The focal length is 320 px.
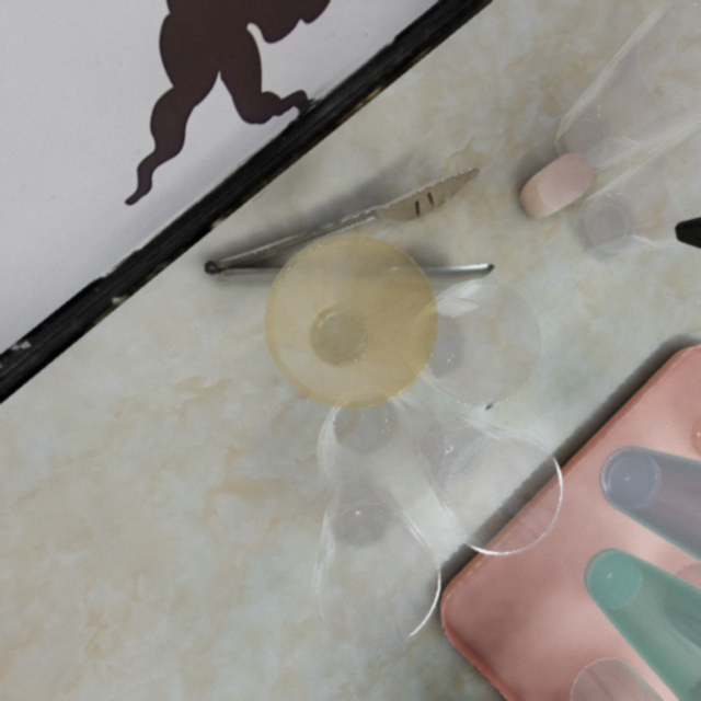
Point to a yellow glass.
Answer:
(326, 308)

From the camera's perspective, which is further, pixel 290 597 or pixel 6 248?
pixel 290 597

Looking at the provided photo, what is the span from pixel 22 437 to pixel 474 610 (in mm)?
432

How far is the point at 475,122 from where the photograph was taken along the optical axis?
0.990ft

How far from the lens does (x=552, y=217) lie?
1.010 ft

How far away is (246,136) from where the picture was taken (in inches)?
11.17

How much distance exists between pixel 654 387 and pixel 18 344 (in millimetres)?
598

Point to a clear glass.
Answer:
(495, 483)

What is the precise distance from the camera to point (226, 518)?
28.2cm

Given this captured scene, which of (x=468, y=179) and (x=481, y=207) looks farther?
(x=481, y=207)

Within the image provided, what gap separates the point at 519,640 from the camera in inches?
11.82

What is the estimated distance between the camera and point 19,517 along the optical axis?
26.8cm

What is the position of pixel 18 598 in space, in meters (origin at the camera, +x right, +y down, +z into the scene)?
(-0.281, 0.210, 0.268)

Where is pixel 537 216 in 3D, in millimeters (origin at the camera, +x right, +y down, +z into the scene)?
(178, -128, 301)

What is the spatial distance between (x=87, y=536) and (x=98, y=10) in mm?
366

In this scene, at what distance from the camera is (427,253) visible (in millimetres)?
298

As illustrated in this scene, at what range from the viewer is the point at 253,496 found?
28.4cm

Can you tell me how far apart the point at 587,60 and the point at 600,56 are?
0.015m
